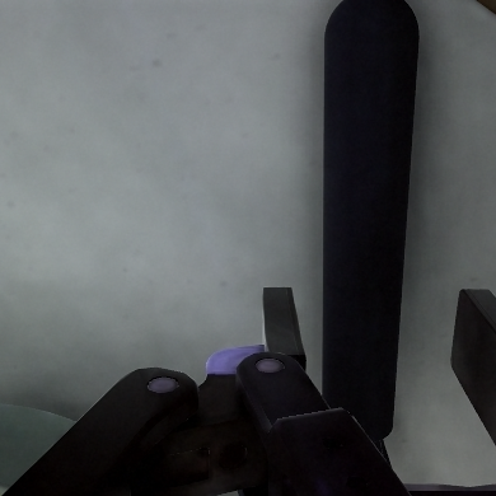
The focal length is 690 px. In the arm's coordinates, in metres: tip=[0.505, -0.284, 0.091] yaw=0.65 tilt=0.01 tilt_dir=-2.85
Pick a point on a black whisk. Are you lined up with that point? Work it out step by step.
Black whisk: at (370, 135)
Going straight down, the gripper lands at: (362, 296)
Gap right in the image ≈ -0.001 m
Gap up in the image ≈ 0.042 m
Image right, in the arm's axes = (cos(yaw), sin(yaw)) = (cos(0.65), sin(0.65)) = (0.796, 0.605)
Image up, in the arm's axes = (-sin(yaw), cos(yaw)) = (-0.605, 0.796)
Move = gap right × image right + gap up × image up = -0.001 × (0.796, 0.605) + 0.042 × (-0.605, 0.796) = (-0.026, 0.033) m
Goal = tip + move = (0.505, -0.284) + (-0.026, 0.033) = (0.479, -0.251) m
Distance to move = √((-0.026)² + 0.033²) = 0.042 m
Lined up (within 0.02 m)? 0.042 ≥ 0.02, so no
